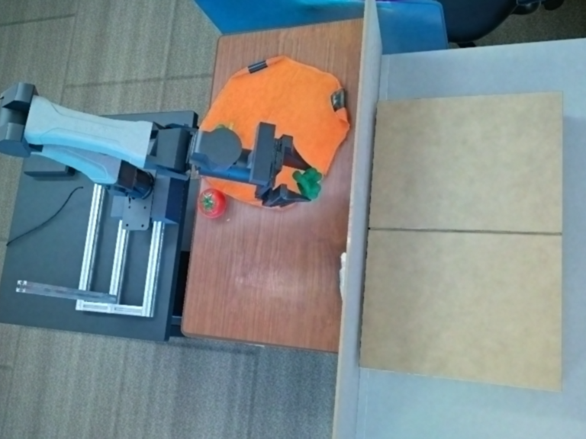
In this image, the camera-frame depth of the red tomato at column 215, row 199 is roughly 113.5 cm.
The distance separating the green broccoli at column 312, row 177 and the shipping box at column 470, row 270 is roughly 31.4 cm.
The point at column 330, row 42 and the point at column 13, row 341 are 176.7 cm apart.
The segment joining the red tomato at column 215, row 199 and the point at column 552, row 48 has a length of 71.8 cm.
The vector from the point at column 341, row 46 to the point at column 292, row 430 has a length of 118.7 cm.
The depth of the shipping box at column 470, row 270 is 100.6 cm.
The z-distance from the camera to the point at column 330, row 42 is 117.8 cm.
